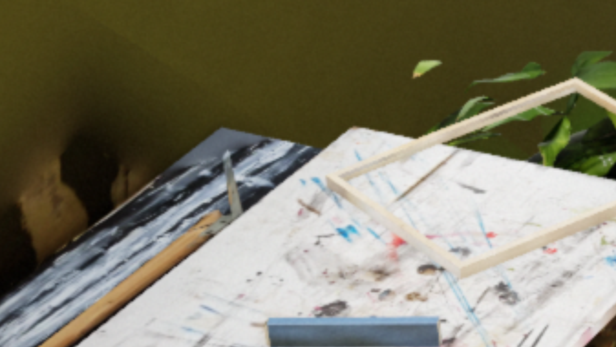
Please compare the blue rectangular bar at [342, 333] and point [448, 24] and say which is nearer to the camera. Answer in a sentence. It looks like the blue rectangular bar at [342, 333] is nearer.
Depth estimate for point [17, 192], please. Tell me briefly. 431 cm from the camera.
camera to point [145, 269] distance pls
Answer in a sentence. Its depth is about 429 cm.
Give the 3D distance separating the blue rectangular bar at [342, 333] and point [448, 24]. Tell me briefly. About 124 cm apart.
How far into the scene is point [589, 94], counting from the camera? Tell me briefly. Somewhere near 455 cm.
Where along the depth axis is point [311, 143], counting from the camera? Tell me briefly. About 490 cm from the camera.
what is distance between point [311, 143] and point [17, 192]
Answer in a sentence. I get 71 cm.
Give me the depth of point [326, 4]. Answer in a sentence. Its depth is about 486 cm.
